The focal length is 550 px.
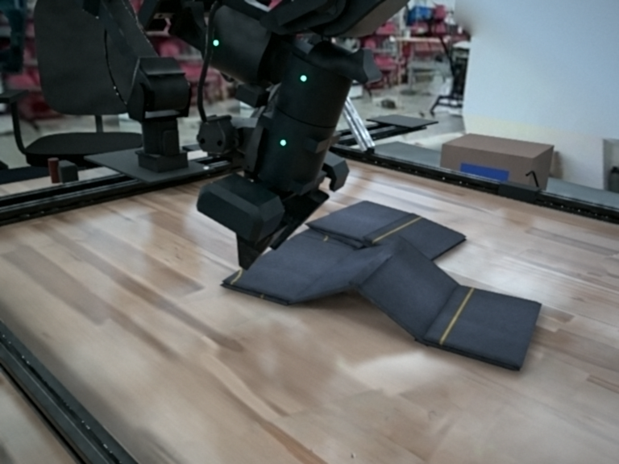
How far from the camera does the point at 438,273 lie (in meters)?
0.589

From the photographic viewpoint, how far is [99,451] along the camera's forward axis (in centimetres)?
34.7

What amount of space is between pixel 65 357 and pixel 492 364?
14.06 inches

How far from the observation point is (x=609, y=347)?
494mm

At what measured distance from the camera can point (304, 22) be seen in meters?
0.414

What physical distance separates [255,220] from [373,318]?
0.175m

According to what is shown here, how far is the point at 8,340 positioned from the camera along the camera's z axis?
1.478 feet

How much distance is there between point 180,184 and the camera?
923mm

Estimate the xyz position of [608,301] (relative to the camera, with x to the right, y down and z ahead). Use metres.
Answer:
(0.310, 0.072, 0.574)

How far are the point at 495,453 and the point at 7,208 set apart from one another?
26.58 inches

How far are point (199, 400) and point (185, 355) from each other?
0.062 metres

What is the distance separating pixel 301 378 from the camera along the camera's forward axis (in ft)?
1.454

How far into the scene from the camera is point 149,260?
0.645 meters

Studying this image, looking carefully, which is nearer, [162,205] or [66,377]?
[66,377]

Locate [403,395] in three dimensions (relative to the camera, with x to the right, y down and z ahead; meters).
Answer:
(0.072, 0.126, 0.425)

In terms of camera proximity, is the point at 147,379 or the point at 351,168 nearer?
the point at 147,379

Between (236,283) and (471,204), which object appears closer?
(236,283)

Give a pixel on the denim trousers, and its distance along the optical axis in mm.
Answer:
(327, 254), 650 mm
